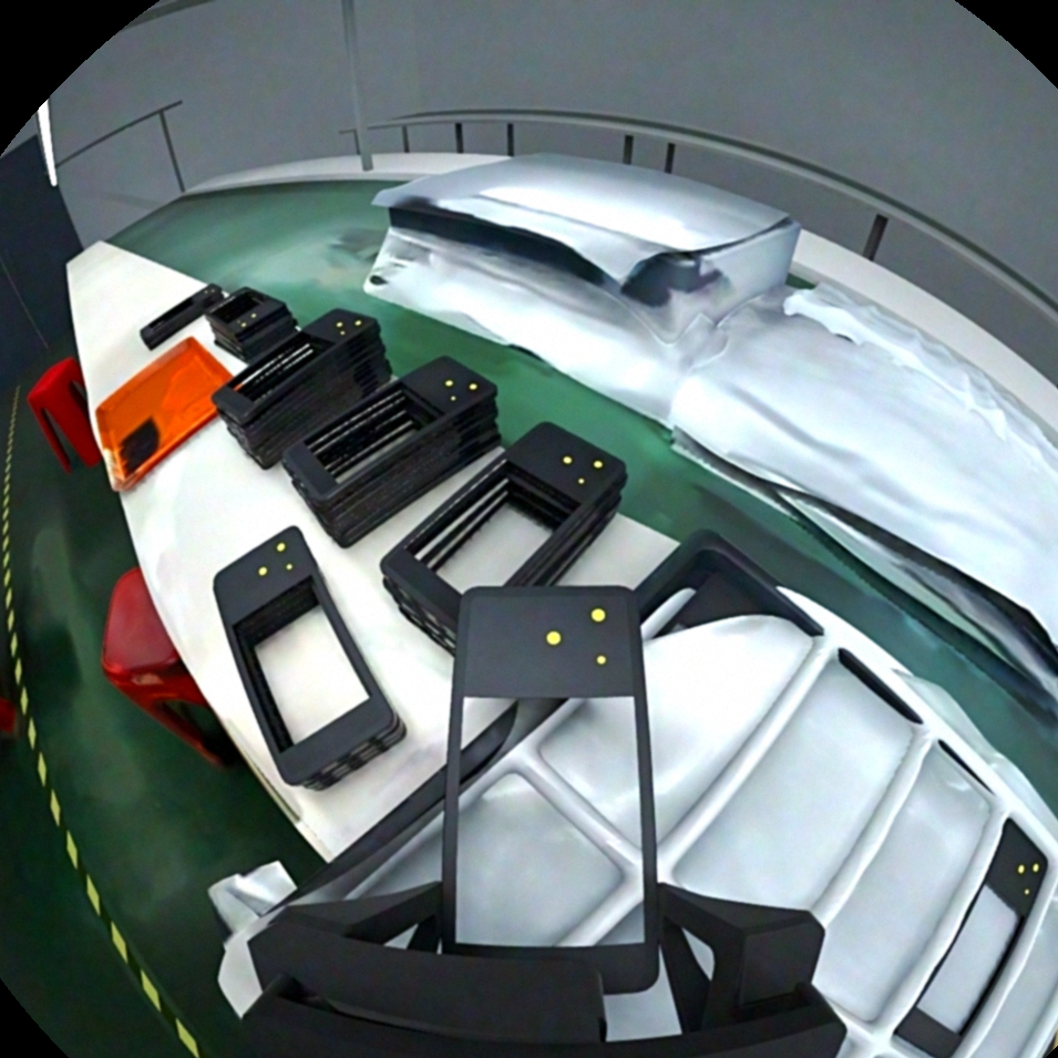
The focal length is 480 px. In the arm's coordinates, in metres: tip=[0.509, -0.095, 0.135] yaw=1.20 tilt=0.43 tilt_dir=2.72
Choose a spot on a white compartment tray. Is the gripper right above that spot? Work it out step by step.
White compartment tray: at (834, 632)
Where the gripper would land: (548, 881)
Error right in the picture ≈ 0.174 m
Error up in the picture ≈ 0.127 m
Picture right, in the arm's axes = (cos(yaw), sin(yaw)) = (cos(1.20), sin(1.20)) = (0.362, 0.932)
Picture up, in the arm's axes = (-sin(yaw), cos(yaw)) = (-0.932, 0.362)
Move = error right × picture right + error up × picture up = 0.174 × (0.362, 0.932) + 0.127 × (-0.932, 0.362) = (-0.055, 0.208) m
Target = tip + move = (0.509, -0.095) + (-0.055, 0.208) = (0.454, 0.113) m
Distance to move = √((-0.055)² + 0.208²) = 0.215 m
Lined up (within 0.02 m)? 0.215 ≥ 0.02, so no
